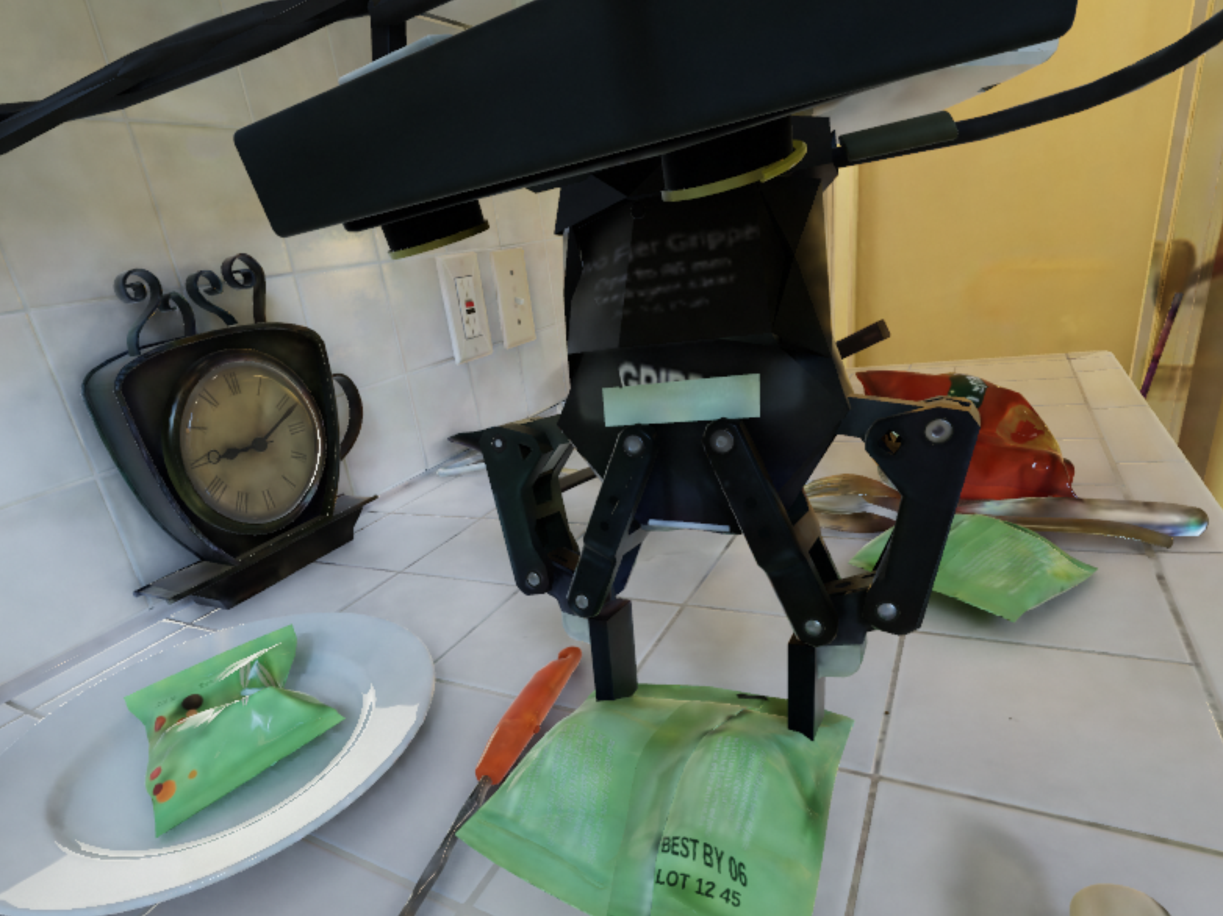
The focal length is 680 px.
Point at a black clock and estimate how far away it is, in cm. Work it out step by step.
Location: (272, 505)
Opposite edges: (188, 275), (271, 586)
Size in pixels = sqrt((271 - 188)**2 + (586 - 275)**2) = 322 px
Physical size ~ 23.3 cm
Distance from the camera = focal length * physical size / size in pixels = 680 * 23.3 / 322 = 49.2 cm
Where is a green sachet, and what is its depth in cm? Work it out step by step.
Location: (696, 833)
Opposite edges: (541, 738), (822, 862)
Size in pixels = sqrt((822 - 541)**2 + (862 - 738)**2) = 307 px
Physical size ~ 8.2 cm
Distance from the camera = focal length * physical size / size in pixels = 680 * 8.2 / 307 = 18.2 cm
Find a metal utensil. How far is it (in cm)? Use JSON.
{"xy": [1086, 508], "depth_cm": 39.5}
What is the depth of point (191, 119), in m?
0.52
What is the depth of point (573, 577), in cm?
22.7
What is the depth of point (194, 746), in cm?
30.4
